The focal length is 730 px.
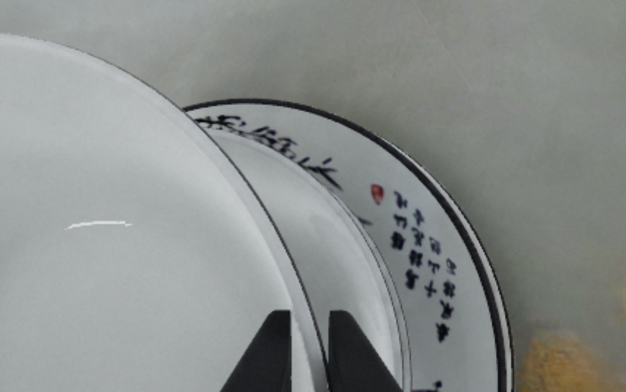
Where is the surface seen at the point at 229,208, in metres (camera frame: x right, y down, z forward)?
(-0.016, 0.002, 0.139)

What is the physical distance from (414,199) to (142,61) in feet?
0.516

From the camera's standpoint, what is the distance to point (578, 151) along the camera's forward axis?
27.2 centimetres

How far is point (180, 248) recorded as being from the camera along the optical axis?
0.165 metres

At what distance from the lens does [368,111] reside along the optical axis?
0.978ft

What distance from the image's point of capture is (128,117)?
0.409 feet

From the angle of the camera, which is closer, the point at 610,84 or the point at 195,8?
the point at 610,84

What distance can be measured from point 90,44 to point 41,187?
7.69 inches

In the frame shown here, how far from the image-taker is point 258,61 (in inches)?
12.45

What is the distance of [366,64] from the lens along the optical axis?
0.991 ft

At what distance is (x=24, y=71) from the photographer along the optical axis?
0.402ft

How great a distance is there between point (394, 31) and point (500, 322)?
0.135m

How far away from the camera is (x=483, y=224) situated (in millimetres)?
277

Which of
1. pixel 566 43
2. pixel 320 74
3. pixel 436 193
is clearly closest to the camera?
pixel 436 193

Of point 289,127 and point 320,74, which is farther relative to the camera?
point 320,74

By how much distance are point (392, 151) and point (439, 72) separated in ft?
0.230

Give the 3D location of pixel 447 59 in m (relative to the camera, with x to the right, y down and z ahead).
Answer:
(0.054, -0.054, 0.293)

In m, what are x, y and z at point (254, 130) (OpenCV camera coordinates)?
(-0.021, -0.024, 0.264)

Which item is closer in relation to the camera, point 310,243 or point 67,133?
point 67,133

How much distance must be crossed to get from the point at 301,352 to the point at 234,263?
27 millimetres

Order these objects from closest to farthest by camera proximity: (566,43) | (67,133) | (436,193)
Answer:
(67,133) < (436,193) < (566,43)

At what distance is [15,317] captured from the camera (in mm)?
175

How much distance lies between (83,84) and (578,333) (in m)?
0.204
